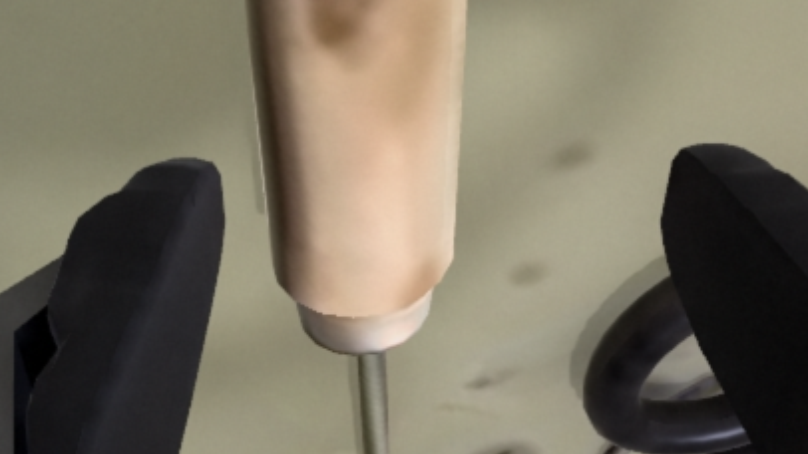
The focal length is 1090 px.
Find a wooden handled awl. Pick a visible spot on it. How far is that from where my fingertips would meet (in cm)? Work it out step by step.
Where the fingertips would meet: pixel (449, 237), depth ~ 8.8 cm
Wooden handled awl: pixel (375, 78), depth ~ 11.2 cm
Forward = object depth - fingertip depth = 11.2 - 8.8 = 2.4 cm
Right of the fingertips ~ -0.6 cm
Down from the fingertips ~ -1.3 cm
Total distance = sqrt(forward**2 + right**2 + down**2) = sqrt(2.4**2 + (-0.6)**2 + (-1.3)**2) = 2.8 cm
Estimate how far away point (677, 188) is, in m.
0.087
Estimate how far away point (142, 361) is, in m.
0.066
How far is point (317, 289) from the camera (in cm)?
13.2
